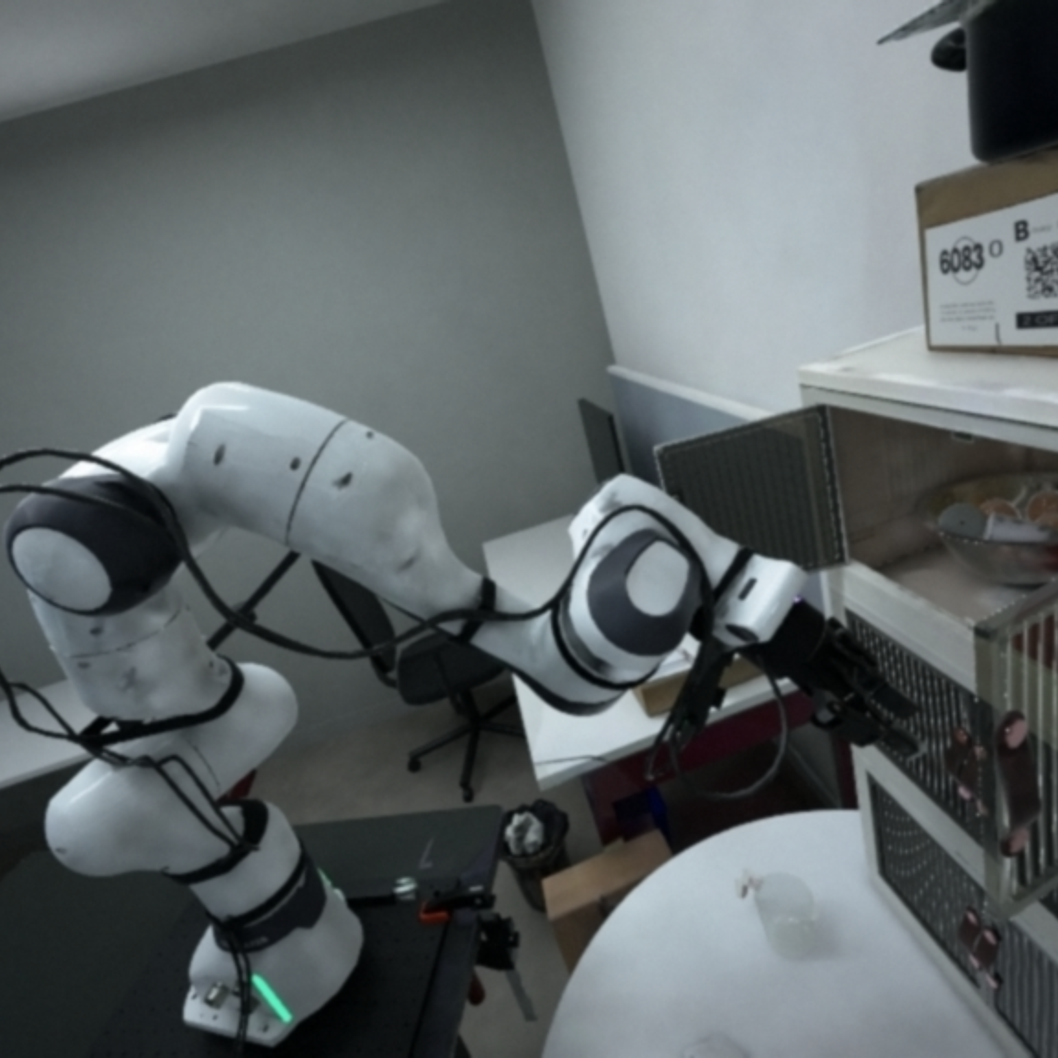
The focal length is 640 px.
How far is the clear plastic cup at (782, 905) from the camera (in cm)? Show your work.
Physical span: about 8.8 cm
Edges: (762, 920), (809, 887)
Apparent span = sqrt((809 - 762)^2 + (920 - 887)^2) = 57 px
Depth = focal length * physical span / apparent span = 640 * 8.8 / 57 = 98.8 cm
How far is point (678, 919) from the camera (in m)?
1.027
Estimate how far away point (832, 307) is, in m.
1.175
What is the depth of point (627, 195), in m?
2.014
